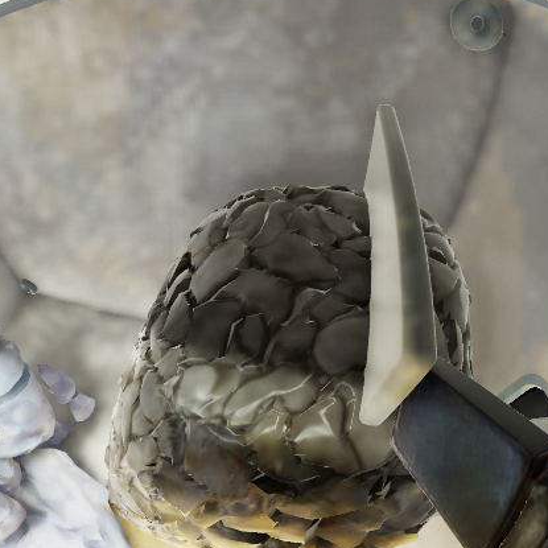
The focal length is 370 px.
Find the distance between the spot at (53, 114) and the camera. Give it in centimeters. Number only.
15.1
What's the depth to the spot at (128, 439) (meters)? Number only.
0.098
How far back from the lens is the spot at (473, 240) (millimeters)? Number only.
150
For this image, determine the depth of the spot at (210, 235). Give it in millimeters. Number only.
122
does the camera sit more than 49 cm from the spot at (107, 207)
No
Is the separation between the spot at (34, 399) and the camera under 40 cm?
Yes
